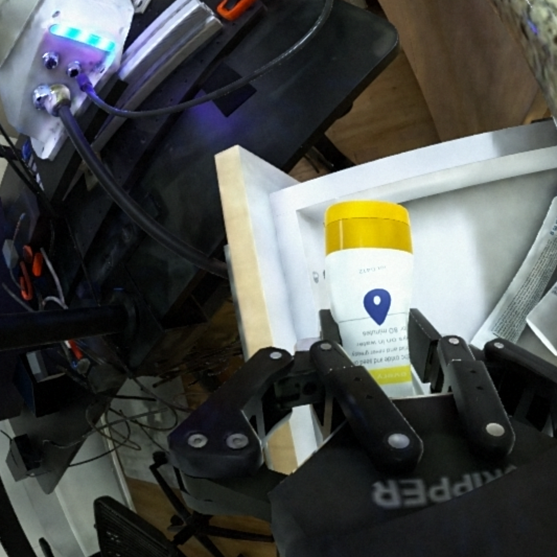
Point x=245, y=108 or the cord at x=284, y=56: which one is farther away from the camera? point x=245, y=108
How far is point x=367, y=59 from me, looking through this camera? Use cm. roughly 22.9 cm
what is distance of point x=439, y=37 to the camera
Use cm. roughly 34.8 cm
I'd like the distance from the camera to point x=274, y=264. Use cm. roughly 20.5 cm
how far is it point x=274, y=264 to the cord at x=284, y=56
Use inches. roughly 6.5 in
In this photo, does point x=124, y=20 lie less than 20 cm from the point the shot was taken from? no
